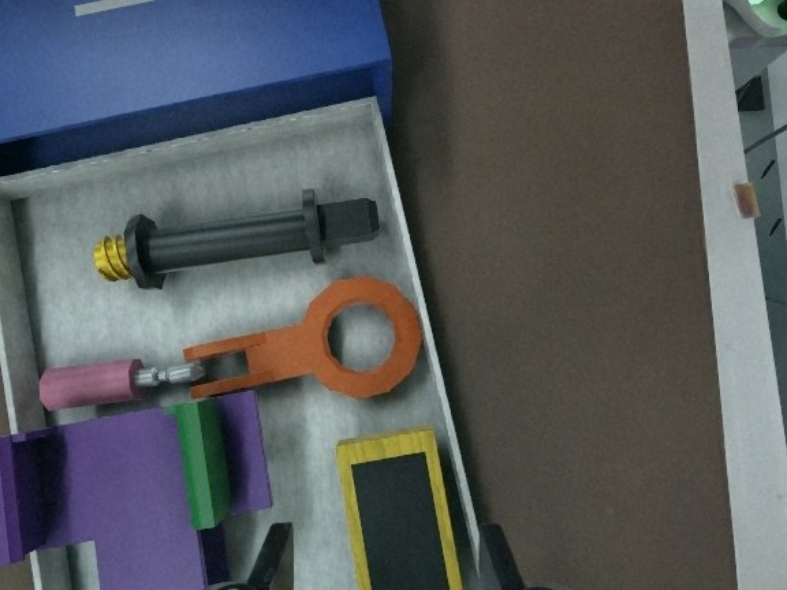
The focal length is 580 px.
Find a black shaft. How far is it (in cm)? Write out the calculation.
Pixel: (232, 235)
Endpoints: (94, 260), (378, 217)
Size in pixels = √((378 − 94)² + (260 − 217)²) = 287 px
Physical size ≈ 12.3 cm
Distance = focal length × physical size ÷ size in pixels = 580 × 12.3 ÷ 287 = 24.9 cm
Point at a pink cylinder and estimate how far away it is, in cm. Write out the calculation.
Pixel: (89, 391)
Endpoints: (39, 390), (204, 370)
Size in pixels = √((204 − 39)² + (390 − 370)²) = 166 px
Physical size ≈ 6.9 cm
Distance = focal length × physical size ÷ size in pixels = 580 × 6.9 ÷ 166 = 24.1 cm
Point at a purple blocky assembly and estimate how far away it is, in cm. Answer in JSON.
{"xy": [179, 484], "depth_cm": 22.7}
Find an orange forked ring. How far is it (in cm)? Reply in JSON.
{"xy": [275, 363], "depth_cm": 25.0}
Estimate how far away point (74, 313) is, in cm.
26.9
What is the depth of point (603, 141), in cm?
28.4
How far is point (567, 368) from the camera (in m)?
0.271
